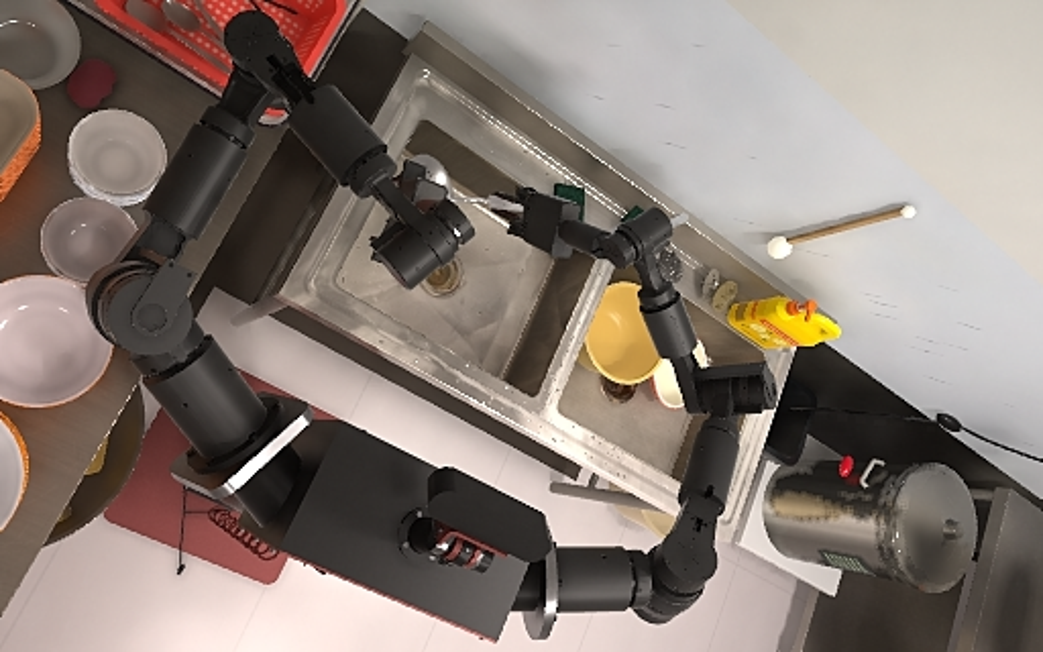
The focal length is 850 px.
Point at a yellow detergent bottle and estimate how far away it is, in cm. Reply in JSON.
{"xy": [793, 331], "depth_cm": 194.6}
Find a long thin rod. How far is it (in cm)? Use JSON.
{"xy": [781, 249], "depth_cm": 183.0}
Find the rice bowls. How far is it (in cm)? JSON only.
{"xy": [123, 155], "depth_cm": 112.3}
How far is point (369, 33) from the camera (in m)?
1.797
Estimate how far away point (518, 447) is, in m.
2.631
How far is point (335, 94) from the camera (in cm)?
97.4
